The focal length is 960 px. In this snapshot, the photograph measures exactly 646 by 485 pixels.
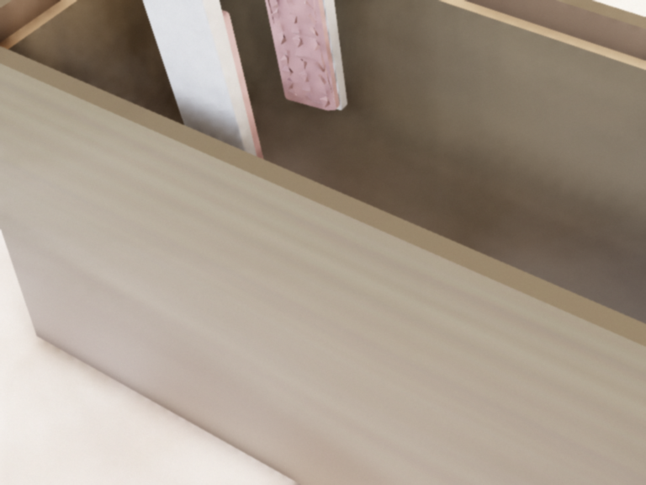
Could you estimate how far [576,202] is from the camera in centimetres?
30.6

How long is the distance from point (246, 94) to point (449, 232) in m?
0.12

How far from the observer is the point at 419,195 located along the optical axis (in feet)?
1.13

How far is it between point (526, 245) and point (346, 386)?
0.10 meters

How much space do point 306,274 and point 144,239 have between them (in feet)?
0.18

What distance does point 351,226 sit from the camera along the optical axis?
21.2 cm

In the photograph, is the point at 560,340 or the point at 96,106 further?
the point at 96,106

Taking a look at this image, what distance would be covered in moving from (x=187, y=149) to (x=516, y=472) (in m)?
0.11

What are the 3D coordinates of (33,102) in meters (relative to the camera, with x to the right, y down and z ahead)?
(-0.075, -0.036, 0.250)

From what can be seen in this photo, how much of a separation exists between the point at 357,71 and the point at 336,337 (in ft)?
0.37

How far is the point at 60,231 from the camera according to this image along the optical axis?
0.944 ft

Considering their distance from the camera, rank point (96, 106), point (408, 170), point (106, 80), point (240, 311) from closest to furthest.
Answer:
point (96, 106) → point (240, 311) → point (106, 80) → point (408, 170)

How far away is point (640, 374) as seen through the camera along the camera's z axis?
7.59 inches

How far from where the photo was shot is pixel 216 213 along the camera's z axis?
23.7cm

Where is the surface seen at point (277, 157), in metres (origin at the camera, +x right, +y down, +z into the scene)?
(-0.018, -0.033, 0.373)

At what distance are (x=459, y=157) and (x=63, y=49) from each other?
0.429 ft

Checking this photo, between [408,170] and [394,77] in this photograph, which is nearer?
[394,77]

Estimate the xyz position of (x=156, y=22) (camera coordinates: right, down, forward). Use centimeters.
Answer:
(-4.2, -5.6, 24.5)

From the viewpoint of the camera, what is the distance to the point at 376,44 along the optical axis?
0.31 meters

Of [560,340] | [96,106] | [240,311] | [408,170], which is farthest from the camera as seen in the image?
[408,170]

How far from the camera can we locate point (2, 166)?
11.06 inches

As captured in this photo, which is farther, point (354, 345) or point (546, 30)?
point (546, 30)

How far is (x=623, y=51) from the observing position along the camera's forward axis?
0.879ft
